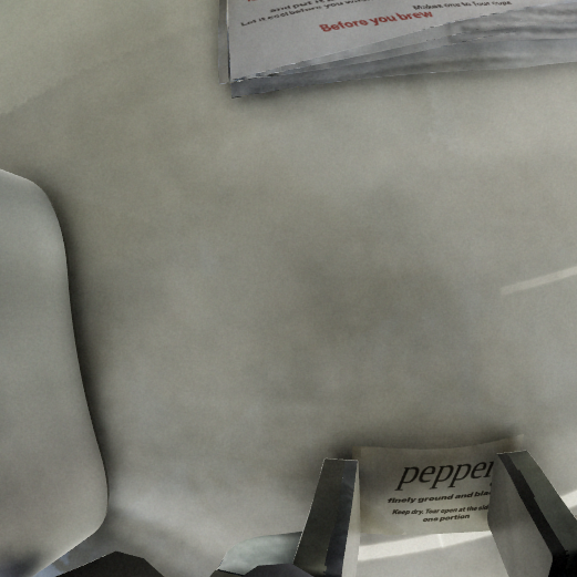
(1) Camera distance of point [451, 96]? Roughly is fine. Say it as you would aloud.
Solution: Eight centimetres.
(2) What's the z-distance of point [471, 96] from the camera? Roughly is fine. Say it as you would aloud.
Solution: Eight centimetres.
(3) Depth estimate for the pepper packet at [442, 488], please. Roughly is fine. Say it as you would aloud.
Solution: Eight centimetres.
